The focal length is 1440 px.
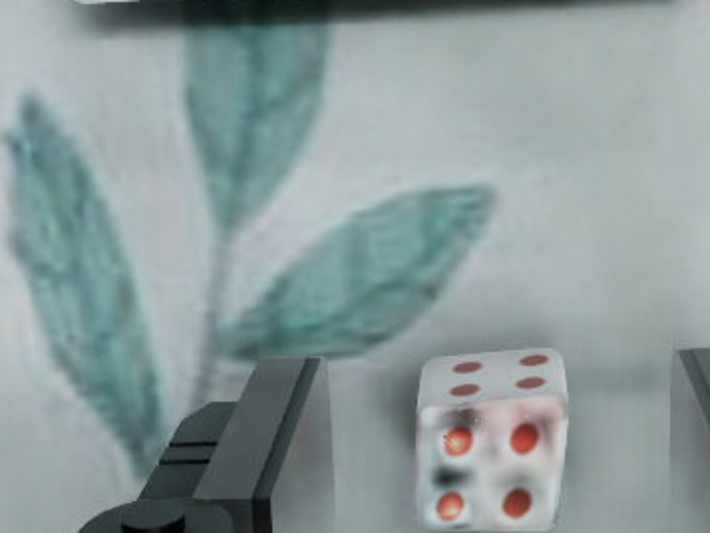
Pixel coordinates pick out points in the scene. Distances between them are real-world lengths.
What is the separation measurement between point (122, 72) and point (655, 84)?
0.198 ft

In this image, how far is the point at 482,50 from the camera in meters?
0.161

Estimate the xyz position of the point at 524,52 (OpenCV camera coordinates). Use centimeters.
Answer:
(1.9, -2.4, 16.1)

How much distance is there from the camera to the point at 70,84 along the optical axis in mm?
167

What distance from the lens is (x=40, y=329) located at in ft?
0.576

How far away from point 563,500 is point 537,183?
40mm

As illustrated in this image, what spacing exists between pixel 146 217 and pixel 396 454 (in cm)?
4.1

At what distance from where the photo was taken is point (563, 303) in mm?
169

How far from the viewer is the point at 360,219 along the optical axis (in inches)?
6.62

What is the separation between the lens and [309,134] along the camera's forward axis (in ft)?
0.544

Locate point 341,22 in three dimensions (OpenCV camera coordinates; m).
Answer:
(-0.001, -0.027, 0.162)

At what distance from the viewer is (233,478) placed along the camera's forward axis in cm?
12.6

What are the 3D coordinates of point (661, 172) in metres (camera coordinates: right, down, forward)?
(0.035, -0.011, 0.163)

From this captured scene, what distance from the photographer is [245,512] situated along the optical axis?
123 mm

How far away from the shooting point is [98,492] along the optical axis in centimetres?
18.1
